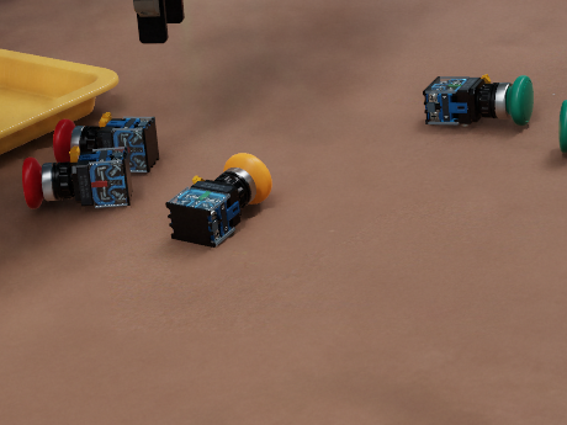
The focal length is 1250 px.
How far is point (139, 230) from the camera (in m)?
0.886
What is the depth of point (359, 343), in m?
0.716
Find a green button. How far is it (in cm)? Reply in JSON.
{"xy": [451, 107], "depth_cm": 98.2}
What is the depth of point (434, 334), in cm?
71.5
